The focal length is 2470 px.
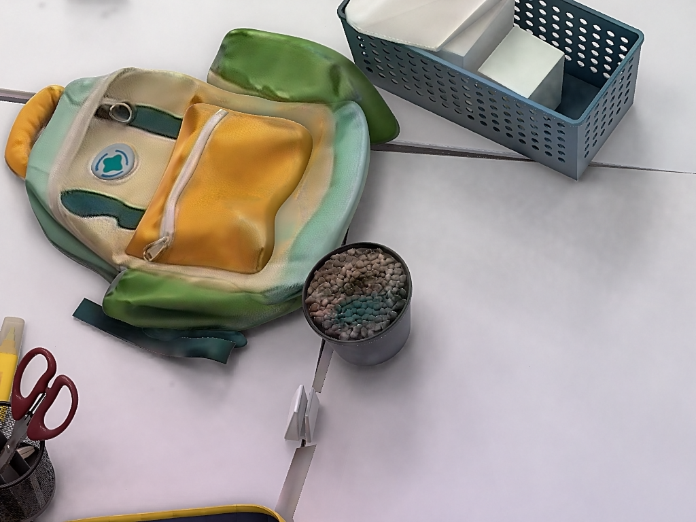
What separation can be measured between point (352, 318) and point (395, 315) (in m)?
0.041

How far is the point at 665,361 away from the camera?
242.2 centimetres

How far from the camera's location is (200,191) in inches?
97.36

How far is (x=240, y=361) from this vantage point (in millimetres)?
2437

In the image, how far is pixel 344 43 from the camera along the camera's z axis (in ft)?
8.577

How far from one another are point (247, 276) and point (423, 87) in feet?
0.919

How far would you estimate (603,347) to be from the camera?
7.977 feet

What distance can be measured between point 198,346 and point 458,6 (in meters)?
0.426

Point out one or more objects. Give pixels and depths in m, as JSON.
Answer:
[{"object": "yellow green small backpack", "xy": [243, 202], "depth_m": 2.462}, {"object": "dark plant pot", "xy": [354, 318], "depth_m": 2.341}, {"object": "large red scissors", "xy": [35, 425], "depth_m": 2.288}, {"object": "blue plastic basket", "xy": [567, 153], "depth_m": 2.475}]

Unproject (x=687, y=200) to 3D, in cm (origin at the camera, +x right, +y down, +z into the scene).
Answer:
(34.5, -6.2, 250.9)

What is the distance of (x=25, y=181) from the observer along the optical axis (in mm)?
2503

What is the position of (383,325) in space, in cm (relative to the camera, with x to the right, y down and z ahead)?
(3.4, 6.1, 233.5)

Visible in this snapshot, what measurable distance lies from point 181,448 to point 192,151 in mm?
306

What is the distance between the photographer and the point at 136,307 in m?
2.430

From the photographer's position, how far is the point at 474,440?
2.388 m
